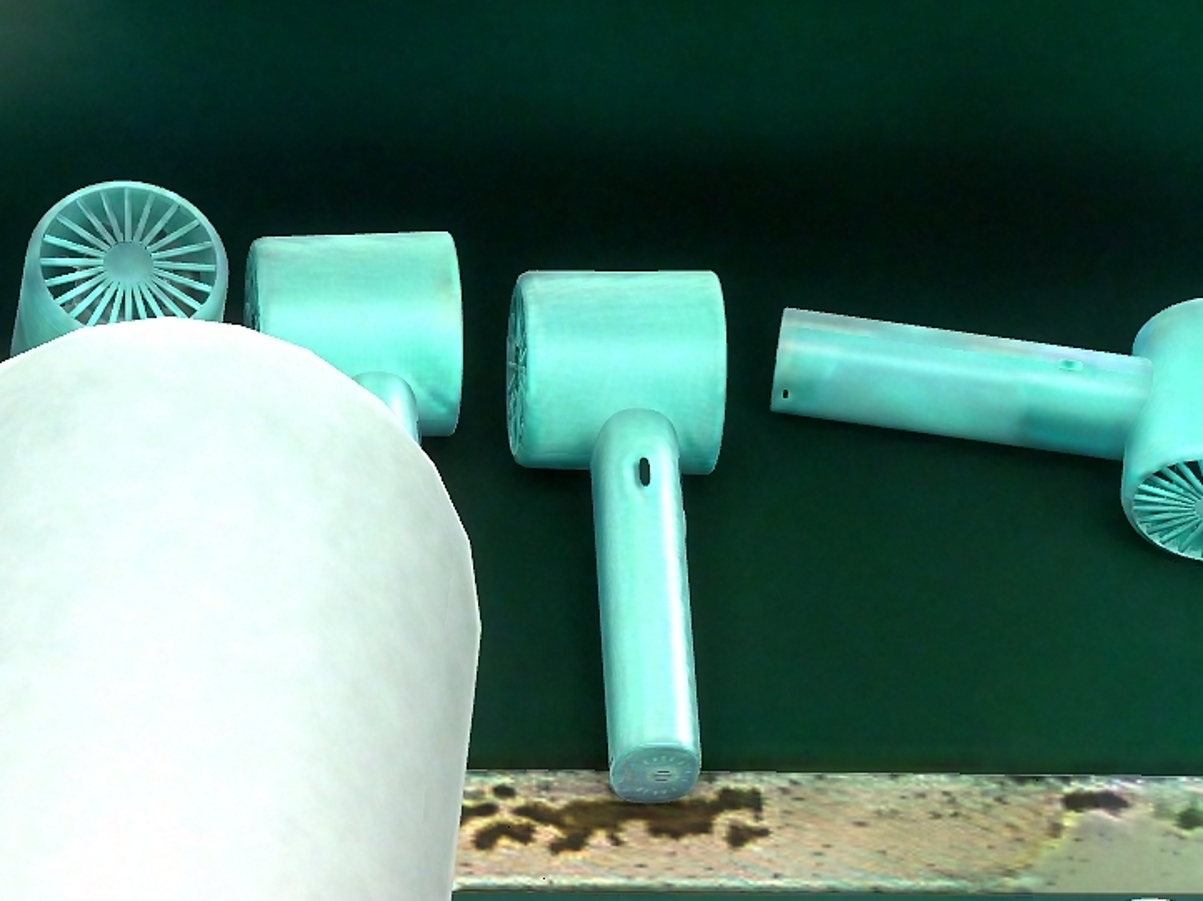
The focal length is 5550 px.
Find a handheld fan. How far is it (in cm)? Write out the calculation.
Position in the image: (620, 335)
Opposite edges: (616, 271), (616, 796)
Apparent span = 796 - 271 = 525 px
True span ~ 14.4 cm
Depth = focal length * true span / apparent span = 5550 * 14.4 / 525 = 152.2 cm
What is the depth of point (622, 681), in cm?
141.6
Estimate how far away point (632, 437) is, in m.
1.45
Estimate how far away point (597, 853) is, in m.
1.42
